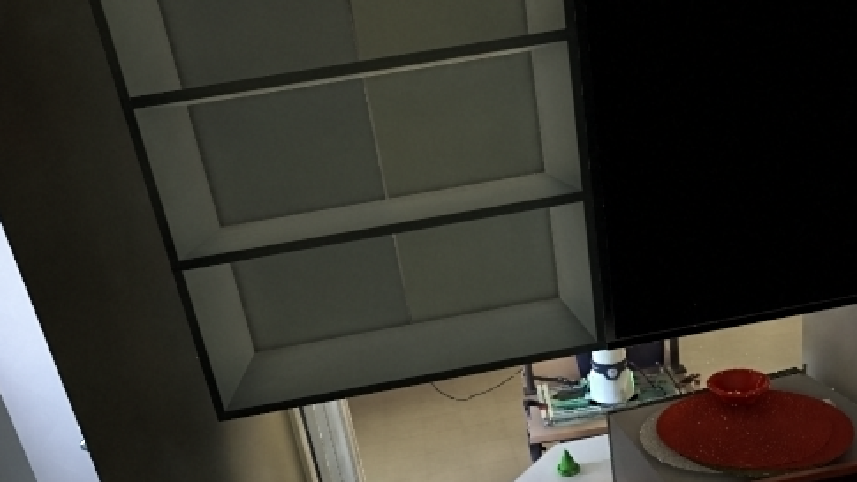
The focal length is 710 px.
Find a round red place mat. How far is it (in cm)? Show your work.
Location: (787, 419)
Endpoints: (657, 432), (830, 427)
Apparent size = sqrt((830 - 657)^2 + (432 - 427)^2) = 173 px
Actual size: about 37.9 cm
Depth = focal length * actual size / apparent size = 710 * 37.9 / 173 = 155.5 cm
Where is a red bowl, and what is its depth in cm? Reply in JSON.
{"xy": [748, 382], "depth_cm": 179.9}
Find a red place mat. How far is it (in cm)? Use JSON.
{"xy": [838, 438], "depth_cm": 154.7}
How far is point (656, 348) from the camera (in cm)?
270.5
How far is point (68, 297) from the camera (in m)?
0.79
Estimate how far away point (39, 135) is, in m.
0.79
